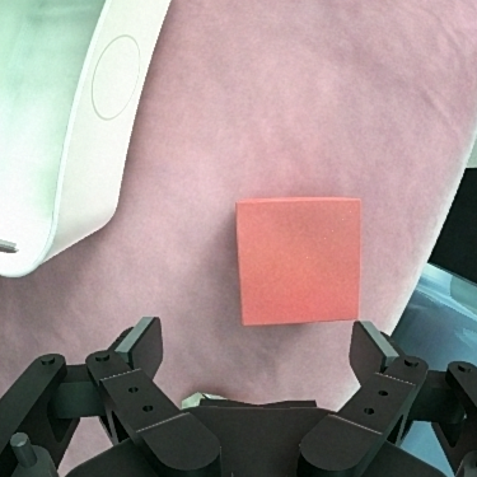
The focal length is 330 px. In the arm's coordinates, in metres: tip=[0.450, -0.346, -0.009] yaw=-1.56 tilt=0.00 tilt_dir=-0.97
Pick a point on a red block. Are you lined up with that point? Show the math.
Red block: pixel (305, 242)
Going straight down, the gripper lands at: (256, 302)
Error right in the image ≈ 0.027 m
Error up in the image ≈ 0.037 m
Image right, in the arm's axes = (cos(yaw), sin(yaw)) = (cos(-1.56), sin(-1.56)) = (0.011, -1.000)
Image up, in the arm's axes = (-sin(yaw), cos(yaw)) = (1.000, 0.011)
Move = error right × image right + error up × image up = 0.027 × (0.011, -1.000) + 0.037 × (1.000, 0.011) = (0.037, -0.027) m
New position = tip + move = (0.450, -0.346) + (0.037, -0.027) = (0.487, -0.373) m
Length of the move = √(0.037² + (-0.027)²) = 0.046 m
Lined up (within 0.02 m)? 0.046 ≥ 0.02, so no
